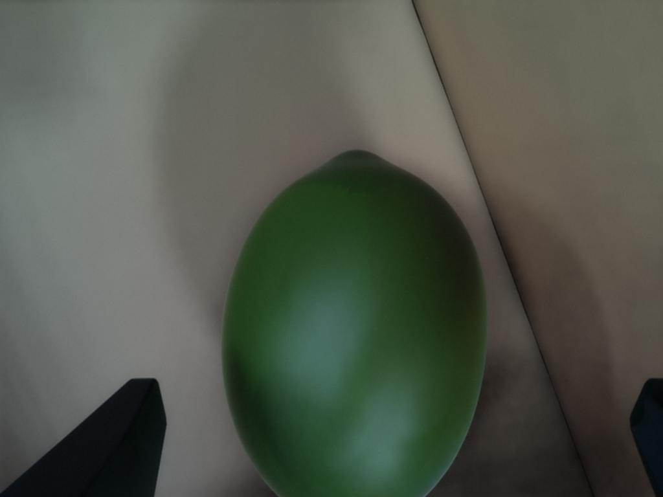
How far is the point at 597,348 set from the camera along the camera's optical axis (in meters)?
0.142

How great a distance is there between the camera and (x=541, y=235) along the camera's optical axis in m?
0.145

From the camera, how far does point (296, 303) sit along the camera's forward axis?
9.8cm

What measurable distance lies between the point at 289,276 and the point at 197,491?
0.078 metres

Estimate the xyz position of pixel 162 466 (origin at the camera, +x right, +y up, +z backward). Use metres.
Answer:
(-0.044, -0.056, -0.143)

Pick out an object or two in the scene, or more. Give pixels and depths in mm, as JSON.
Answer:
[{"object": "green lime", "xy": [354, 269], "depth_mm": 97}]

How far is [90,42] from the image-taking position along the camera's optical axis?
0.142 metres

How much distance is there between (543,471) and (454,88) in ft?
0.384

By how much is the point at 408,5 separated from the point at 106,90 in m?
0.088

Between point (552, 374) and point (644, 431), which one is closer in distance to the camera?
point (644, 431)

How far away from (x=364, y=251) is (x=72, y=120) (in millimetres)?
90

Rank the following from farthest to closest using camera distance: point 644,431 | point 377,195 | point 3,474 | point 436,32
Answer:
point 436,32, point 3,474, point 377,195, point 644,431

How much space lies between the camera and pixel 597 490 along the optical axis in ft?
0.546

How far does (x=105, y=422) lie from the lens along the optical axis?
0.244 ft

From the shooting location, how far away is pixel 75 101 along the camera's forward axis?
5.54 inches

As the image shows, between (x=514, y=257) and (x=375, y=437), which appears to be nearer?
(x=375, y=437)

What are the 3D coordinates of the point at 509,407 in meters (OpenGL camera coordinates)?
(0.053, -0.047, -0.164)

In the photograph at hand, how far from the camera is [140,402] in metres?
0.079
